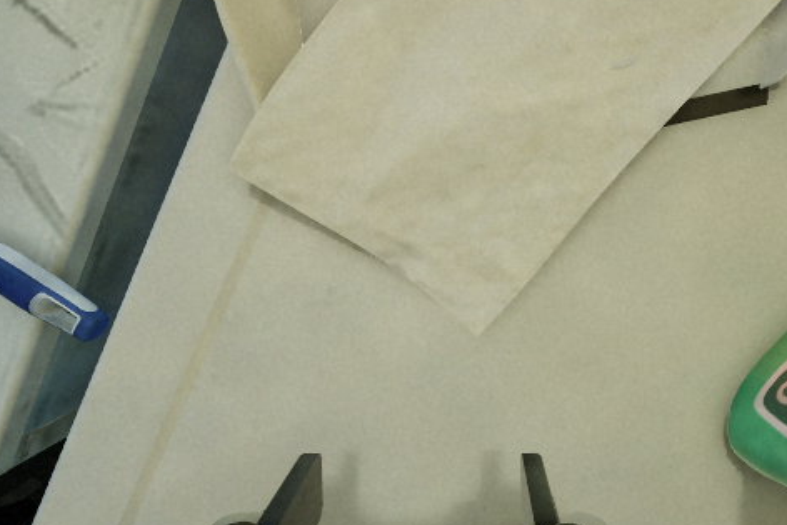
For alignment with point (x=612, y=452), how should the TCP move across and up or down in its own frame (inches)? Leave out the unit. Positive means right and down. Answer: 3.7, 2.0
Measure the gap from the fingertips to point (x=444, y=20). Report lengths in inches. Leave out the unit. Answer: 7.7
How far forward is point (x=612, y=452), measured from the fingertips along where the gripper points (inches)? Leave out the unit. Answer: 4.2
